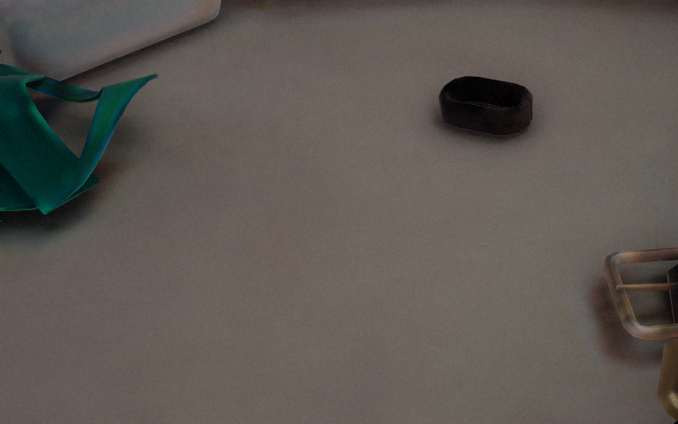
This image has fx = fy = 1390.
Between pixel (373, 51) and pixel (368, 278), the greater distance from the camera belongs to pixel (373, 51).
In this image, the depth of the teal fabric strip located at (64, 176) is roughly 35.2cm.
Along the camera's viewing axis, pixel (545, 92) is 38.2cm out.
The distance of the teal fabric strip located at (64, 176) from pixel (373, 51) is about 10.7cm.
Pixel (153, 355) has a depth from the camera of 30.7cm.
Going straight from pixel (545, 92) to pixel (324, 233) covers 8.4cm.
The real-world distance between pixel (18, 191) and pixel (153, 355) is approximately 6.9cm.
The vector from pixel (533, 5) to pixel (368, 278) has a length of 14.0cm.
